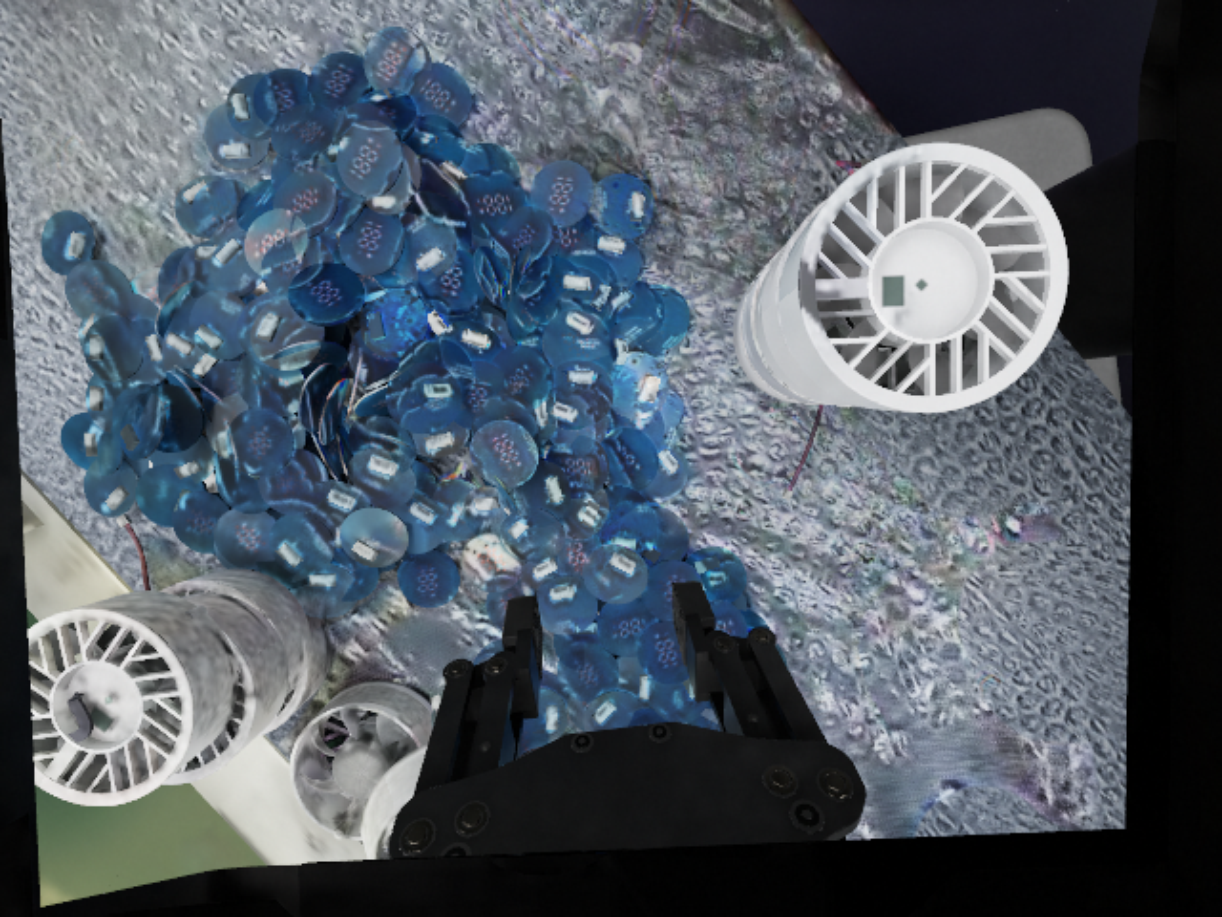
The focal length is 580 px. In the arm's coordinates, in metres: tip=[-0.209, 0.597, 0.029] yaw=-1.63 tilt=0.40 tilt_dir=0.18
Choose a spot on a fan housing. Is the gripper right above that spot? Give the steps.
Fan housing: at (909, 211)
Going straight down, the gripper lands at: (617, 526)
Error right in the picture: about 0.104 m
Error up in the picture: about 0.114 m
Picture right, in the arm's axes = (cos(yaw), sin(yaw)) = (cos(-1.63), sin(-1.63)) = (-0.059, -0.998)
Picture up, in the arm's axes = (-sin(yaw), cos(yaw)) = (0.998, -0.059)
Move = error right * picture right + error up * picture up = 0.104 * (-0.059, -0.998) + 0.114 * (0.998, -0.059) = (0.108, -0.111) m
Target = tip + move = (-0.209, 0.597) + (0.108, -0.111) = (-0.101, 0.486) m
Length of the move = sqrt(0.108^2 + (-0.111)^2) = 0.155 m
Lined up (within 0.02 m)? 0.155 >= 0.02, so no
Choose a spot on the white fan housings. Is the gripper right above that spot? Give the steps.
White fan housings: at (772, 281)
Going straight down, the gripper lands at: (617, 526)
Error right in the picture: about 0.065 m
Error up in the picture: about 0.100 m
Picture right, in the arm's axes = (cos(yaw), sin(yaw)) = (cos(-1.63), sin(-1.63)) = (-0.059, -0.998)
Picture up, in the arm's axes = (-sin(yaw), cos(yaw)) = (0.998, -0.059)
Move = error right * picture right + error up * picture up = 0.065 * (-0.059, -0.998) + 0.100 * (0.998, -0.059) = (0.096, -0.071) m
Target = tip + move = (-0.209, 0.597) + (0.096, -0.071) = (-0.113, 0.526) m
Length of the move = sqrt(0.096^2 + (-0.071)^2) = 0.119 m
Lined up (within 0.02 m)? 0.119 >= 0.02, so no
